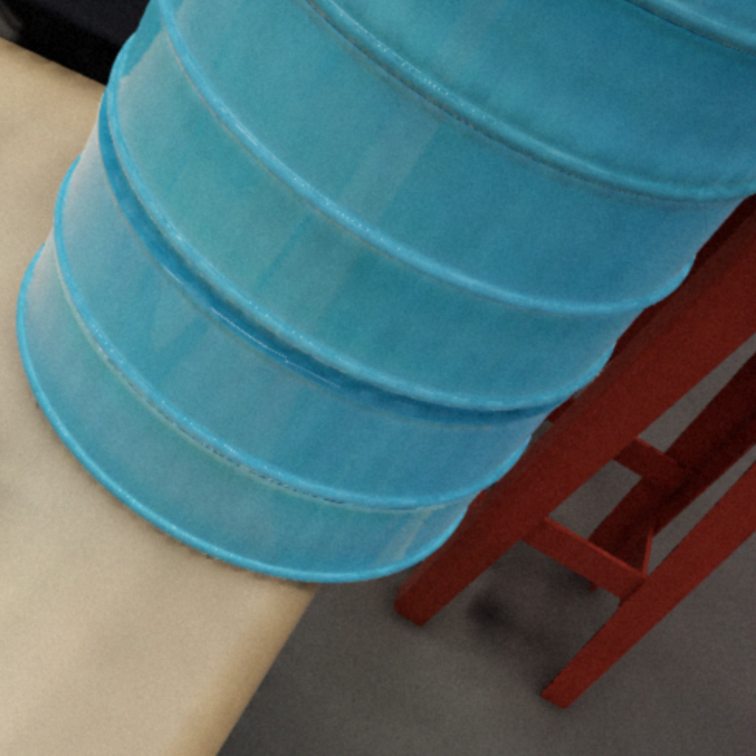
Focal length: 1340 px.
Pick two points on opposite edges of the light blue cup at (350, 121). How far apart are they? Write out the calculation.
Actual span ≈ 6.3 cm
Endpoints: (164, 29), (679, 284)
Apparent span = √((679 - 164)² + (284 - 29)²) = 575 px
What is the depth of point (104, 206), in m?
0.159
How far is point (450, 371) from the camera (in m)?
0.149
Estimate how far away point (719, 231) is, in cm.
141.5
